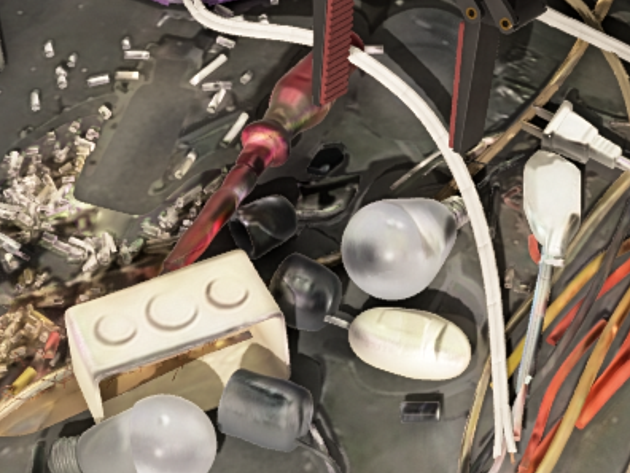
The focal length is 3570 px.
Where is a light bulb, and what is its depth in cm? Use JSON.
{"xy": [392, 258], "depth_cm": 184.8}
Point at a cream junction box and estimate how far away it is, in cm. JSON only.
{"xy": [167, 328], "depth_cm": 180.8}
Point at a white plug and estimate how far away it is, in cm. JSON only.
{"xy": [565, 132], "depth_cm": 192.8}
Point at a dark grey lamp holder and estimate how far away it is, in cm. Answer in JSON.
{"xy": [277, 402], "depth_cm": 180.3}
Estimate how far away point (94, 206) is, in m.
1.935
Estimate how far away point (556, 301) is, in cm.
186.6
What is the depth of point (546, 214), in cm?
189.3
